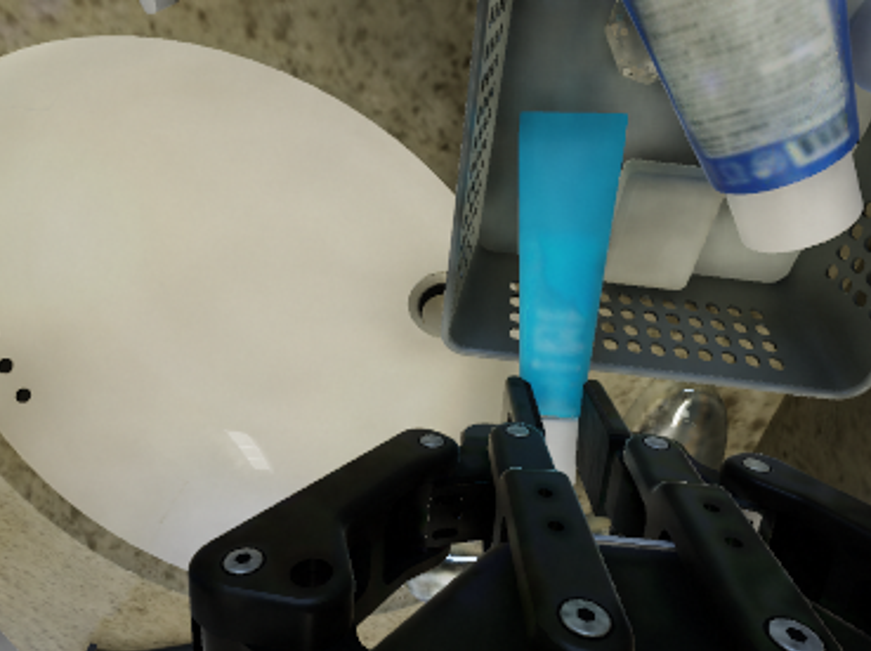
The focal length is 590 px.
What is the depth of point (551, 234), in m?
0.163
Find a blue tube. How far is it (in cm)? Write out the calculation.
Position in the image: (567, 220)
Endpoints: (573, 113), (573, 417)
Size in pixels = 417 - 113 = 304 px
Physical size ≈ 8.5 cm
Depth = focal length · physical size / size in pixels = 590 · 8.5 / 304 = 16.5 cm
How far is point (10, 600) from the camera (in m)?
0.497
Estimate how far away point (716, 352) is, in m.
0.215
